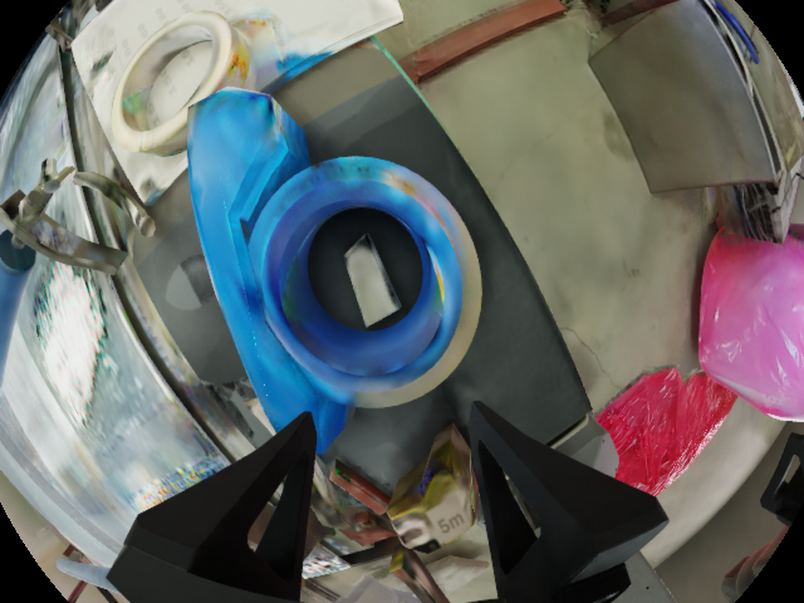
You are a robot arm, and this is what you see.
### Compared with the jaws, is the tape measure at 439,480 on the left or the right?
right

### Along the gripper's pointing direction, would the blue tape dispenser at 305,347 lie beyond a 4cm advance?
No

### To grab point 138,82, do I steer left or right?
left

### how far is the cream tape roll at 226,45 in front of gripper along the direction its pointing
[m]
0.074

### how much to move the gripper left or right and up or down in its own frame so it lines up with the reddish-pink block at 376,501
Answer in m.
0.013 left, 0.121 down

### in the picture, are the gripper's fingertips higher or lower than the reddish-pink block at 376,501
Higher

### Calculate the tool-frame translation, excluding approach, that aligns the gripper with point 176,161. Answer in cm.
13.4 left, 10.8 up

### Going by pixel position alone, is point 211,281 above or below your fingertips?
Above

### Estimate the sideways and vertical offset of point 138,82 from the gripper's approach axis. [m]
0.169 left, 0.174 up

